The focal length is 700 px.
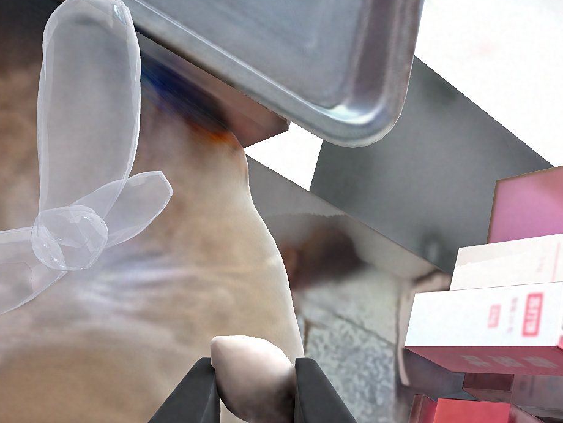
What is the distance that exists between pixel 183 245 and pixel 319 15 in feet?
0.431

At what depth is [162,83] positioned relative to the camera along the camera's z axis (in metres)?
0.331

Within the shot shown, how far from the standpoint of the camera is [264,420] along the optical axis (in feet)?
0.365

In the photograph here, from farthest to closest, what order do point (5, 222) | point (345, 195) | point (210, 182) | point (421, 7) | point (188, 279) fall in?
point (345, 195) → point (421, 7) → point (210, 182) → point (188, 279) → point (5, 222)

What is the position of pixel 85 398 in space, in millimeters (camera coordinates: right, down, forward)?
(-72, 68, 254)

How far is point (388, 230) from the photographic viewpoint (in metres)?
1.609

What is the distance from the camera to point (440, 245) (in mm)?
1710

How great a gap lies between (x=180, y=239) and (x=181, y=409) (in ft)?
0.668

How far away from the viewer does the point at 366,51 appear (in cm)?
34.1

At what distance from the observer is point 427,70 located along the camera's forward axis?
1785 mm

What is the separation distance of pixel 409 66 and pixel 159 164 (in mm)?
131

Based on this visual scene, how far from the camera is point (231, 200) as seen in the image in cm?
33.6

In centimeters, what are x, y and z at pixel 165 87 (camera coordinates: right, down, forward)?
(-5.5, -5.9, 33.1)

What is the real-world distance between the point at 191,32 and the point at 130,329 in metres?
0.118

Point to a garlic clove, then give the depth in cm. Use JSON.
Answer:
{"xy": [264, 377], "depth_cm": 10.5}

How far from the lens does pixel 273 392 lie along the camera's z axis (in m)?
0.107

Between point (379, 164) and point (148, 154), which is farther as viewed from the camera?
point (379, 164)

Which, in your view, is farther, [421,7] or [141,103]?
[421,7]
